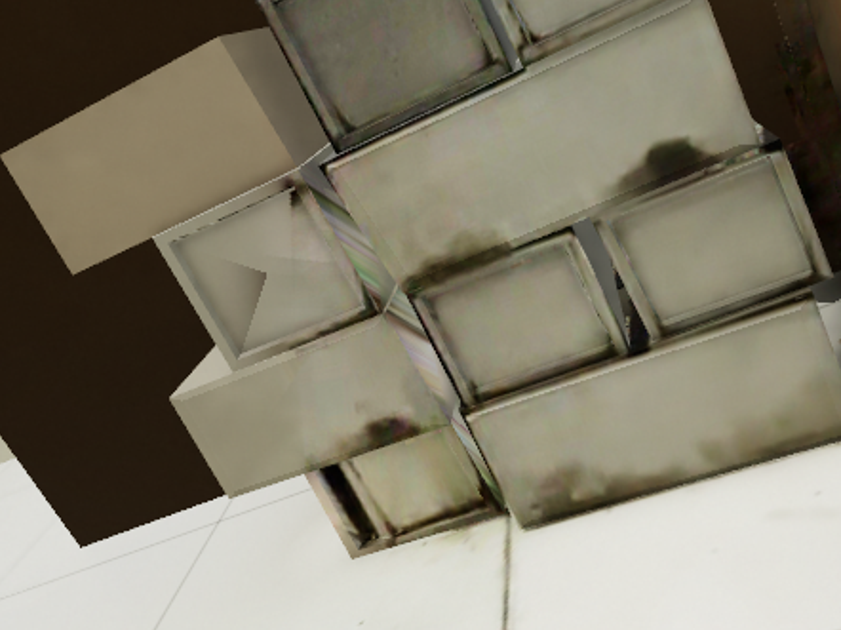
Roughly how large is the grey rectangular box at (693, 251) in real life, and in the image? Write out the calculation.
Physical span ≈ 10.5 cm
Edge pixels: (624, 287), (802, 195)
Span in the image = √((802 - 624)² + (287 - 195)²) = 200 px
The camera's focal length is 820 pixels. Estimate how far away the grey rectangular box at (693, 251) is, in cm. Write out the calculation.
Depth = focal length × physical span / span in the image = 820 × 10.5 / 200 = 43.0 cm
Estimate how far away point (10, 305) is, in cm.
76.2
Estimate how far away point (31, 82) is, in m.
0.681
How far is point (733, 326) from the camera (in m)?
0.458
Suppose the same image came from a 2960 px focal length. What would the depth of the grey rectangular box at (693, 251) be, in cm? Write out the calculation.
Depth = focal length × physical span / span in the image = 2960 × 10.5 / 200 = 155.4 cm
